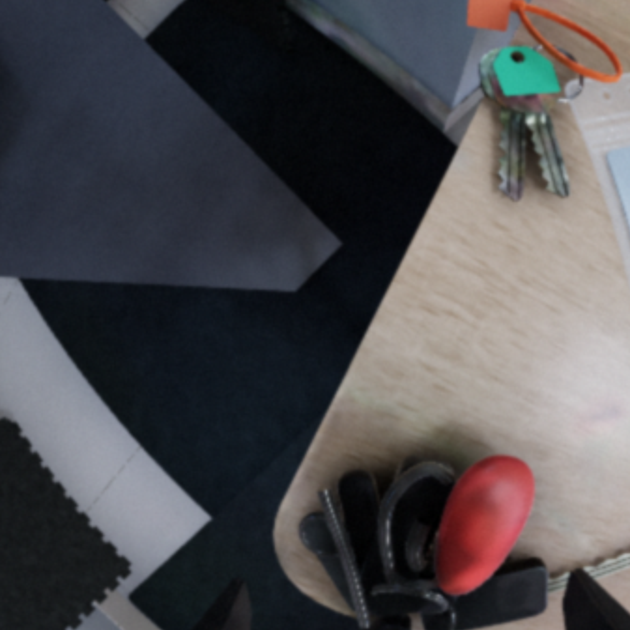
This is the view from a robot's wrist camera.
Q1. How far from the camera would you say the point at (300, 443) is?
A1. 91.8 centimetres

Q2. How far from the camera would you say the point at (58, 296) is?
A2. 102.6 centimetres

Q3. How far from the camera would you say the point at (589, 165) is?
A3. 11.4 centimetres

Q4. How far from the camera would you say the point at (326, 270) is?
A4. 89.3 centimetres

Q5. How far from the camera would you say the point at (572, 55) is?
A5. 11.2 centimetres

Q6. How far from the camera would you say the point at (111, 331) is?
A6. 99.6 centimetres

